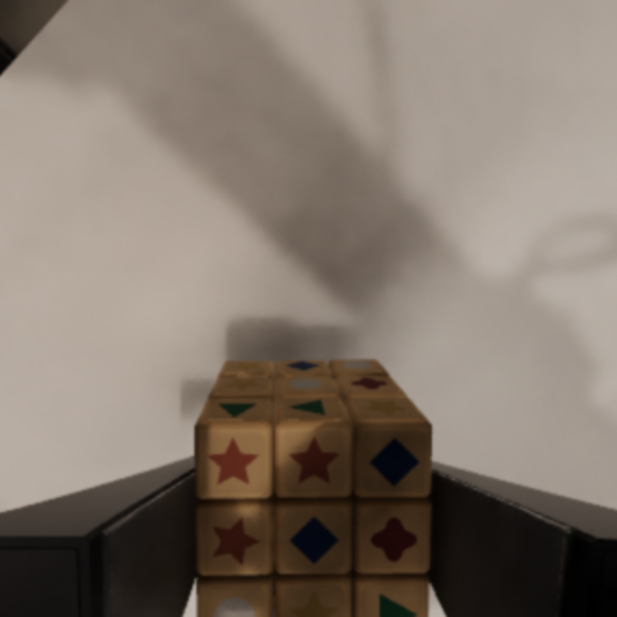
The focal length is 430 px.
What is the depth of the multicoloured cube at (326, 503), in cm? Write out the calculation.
Actual span: about 5.6 cm
Endpoints: (196, 503), (431, 503)
Span in the image = 431 - 196 = 235 px
Distance from the camera = focal length * actual span / span in the image = 430 * 5.6 / 235 = 10.2 cm
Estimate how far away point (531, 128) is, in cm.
18.7
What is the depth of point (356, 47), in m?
0.184
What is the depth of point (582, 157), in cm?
18.8
